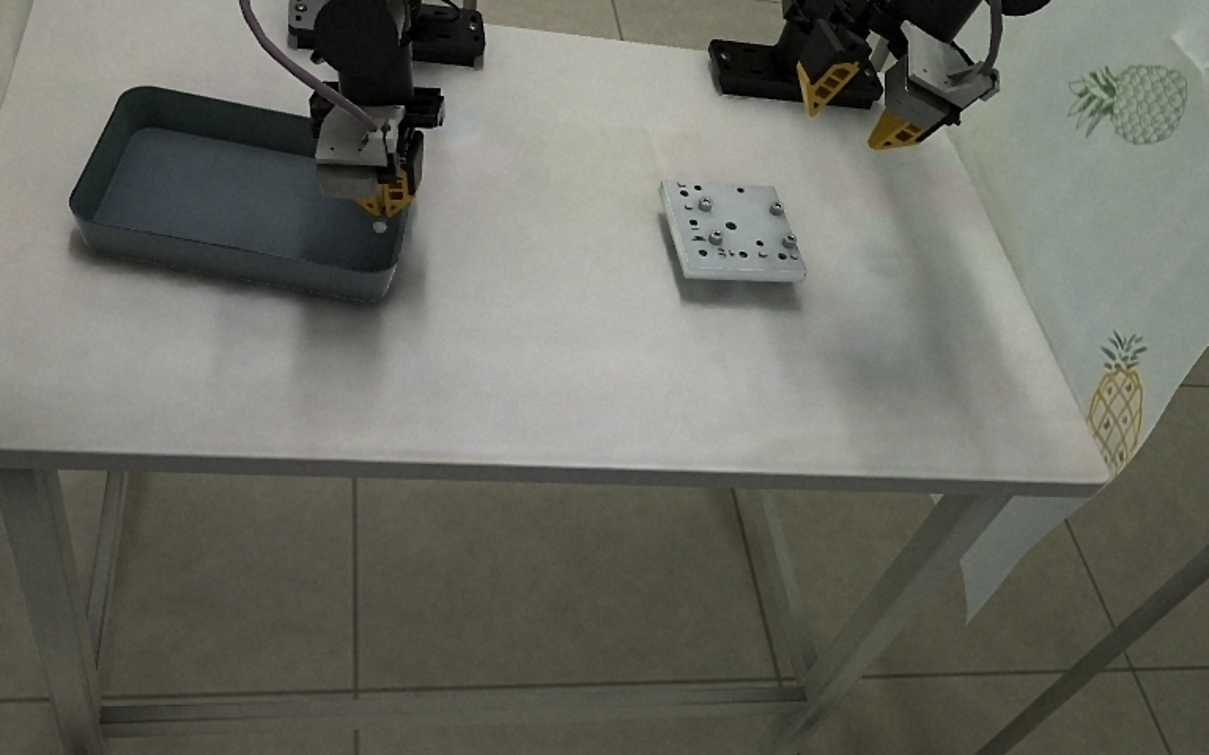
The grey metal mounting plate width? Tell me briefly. About 11.5 cm, judging by the image.
